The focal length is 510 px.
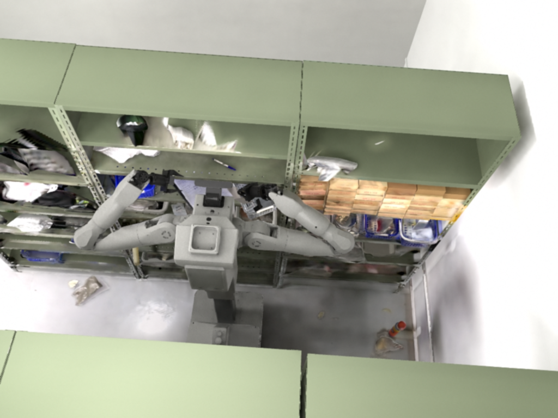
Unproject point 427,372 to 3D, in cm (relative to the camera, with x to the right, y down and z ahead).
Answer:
(49.3, 54.4, 170.0)

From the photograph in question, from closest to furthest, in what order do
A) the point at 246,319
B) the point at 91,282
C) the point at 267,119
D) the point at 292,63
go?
the point at 267,119 < the point at 292,63 < the point at 246,319 < the point at 91,282

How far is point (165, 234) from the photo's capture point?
2.445 metres

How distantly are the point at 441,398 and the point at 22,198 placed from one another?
2563mm

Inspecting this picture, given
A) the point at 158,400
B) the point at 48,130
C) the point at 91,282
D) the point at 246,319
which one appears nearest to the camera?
the point at 158,400

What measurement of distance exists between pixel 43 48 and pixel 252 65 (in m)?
0.966

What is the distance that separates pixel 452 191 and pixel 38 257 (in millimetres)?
2941

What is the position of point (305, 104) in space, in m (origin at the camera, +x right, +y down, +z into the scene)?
(0.116, -0.462, 2.254)

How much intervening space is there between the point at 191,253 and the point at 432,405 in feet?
3.697

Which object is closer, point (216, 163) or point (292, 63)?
point (292, 63)

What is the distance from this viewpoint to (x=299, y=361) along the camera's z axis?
67.04 inches

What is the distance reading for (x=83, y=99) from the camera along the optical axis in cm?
222.0

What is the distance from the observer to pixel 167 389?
1643 millimetres

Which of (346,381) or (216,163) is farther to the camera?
(216,163)

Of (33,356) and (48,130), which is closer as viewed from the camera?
(33,356)

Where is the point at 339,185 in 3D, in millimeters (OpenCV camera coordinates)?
(309, -119, 2625)

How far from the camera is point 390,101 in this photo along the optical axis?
7.482 ft

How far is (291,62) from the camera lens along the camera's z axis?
7.794 ft

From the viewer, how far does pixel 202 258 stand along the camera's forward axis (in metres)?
2.224

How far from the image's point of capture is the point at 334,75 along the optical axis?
2.346 meters

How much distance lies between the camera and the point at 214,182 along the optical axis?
2.371m

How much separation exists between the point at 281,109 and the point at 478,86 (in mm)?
917

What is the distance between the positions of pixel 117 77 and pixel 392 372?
168.0cm
